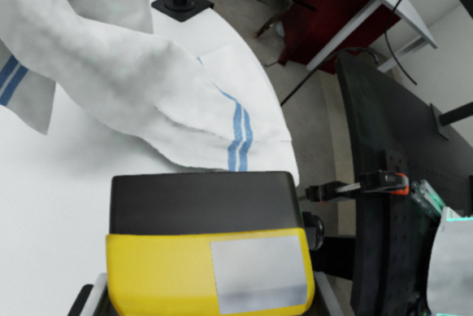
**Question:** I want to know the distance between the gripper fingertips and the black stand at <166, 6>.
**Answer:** 38.6 cm

